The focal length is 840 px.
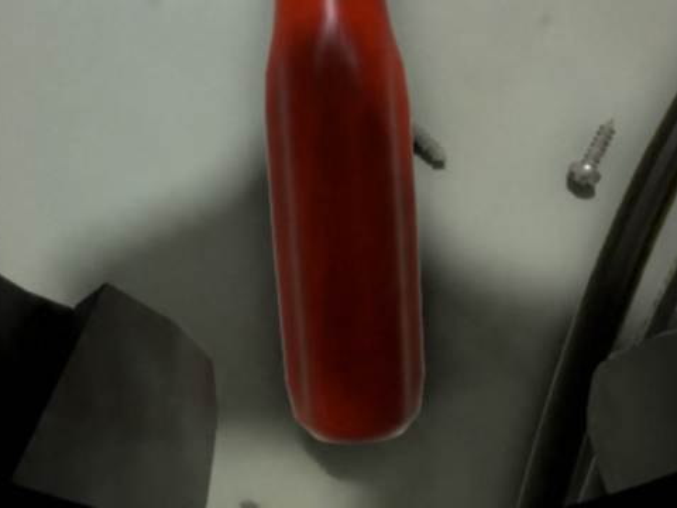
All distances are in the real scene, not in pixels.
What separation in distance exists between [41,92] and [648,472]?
138 millimetres

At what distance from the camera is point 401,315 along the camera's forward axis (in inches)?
6.08

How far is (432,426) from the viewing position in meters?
0.178

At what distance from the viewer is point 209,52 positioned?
0.174m

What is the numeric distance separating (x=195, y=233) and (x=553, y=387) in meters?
0.081

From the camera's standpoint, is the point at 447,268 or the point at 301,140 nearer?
the point at 301,140

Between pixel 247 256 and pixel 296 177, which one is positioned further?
pixel 247 256

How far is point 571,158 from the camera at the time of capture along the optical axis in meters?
0.176

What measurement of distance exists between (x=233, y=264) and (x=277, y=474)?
1.80 inches

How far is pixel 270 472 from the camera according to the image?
17.8 centimetres

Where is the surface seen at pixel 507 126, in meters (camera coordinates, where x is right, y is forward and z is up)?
(0.035, 0.176, 0.027)

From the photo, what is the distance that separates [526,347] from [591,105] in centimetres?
5.3

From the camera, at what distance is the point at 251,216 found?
0.577 ft

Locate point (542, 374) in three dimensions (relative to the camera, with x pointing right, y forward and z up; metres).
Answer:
(0.043, 0.178, -0.026)

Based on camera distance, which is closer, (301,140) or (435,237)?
(301,140)

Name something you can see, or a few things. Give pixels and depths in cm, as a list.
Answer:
- thick black cables (590, 322): 16.9 cm
- red handled screwdriver (320, 64): 15.0 cm
- small silver screw (418, 134): 17.1 cm

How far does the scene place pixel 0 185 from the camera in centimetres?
17.5

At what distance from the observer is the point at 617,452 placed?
106mm
